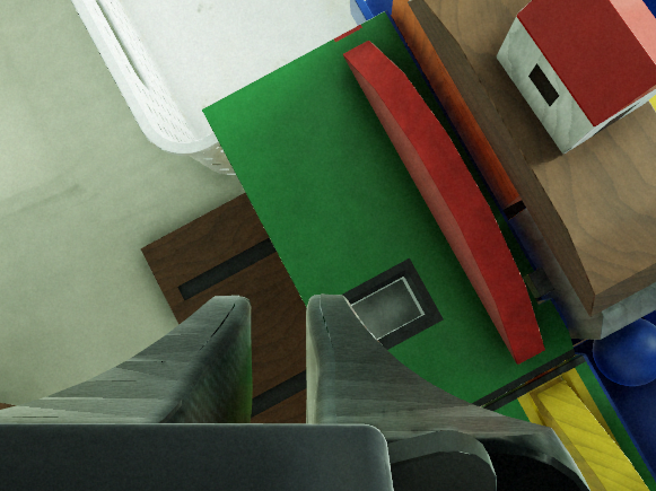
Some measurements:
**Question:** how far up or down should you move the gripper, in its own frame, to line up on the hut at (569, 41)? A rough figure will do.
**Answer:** up by 5 cm

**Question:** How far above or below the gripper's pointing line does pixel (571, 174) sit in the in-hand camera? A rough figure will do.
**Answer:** up by 2 cm

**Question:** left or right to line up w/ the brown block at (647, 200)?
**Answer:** right

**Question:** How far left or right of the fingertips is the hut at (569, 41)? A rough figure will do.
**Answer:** right by 6 cm

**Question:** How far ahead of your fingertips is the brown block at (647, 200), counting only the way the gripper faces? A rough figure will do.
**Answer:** 5 cm

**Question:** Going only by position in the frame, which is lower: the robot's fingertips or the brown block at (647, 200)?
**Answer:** the robot's fingertips

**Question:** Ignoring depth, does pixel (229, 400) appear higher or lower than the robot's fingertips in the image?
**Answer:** lower

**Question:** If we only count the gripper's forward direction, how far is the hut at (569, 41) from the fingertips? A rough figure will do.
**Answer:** 4 cm

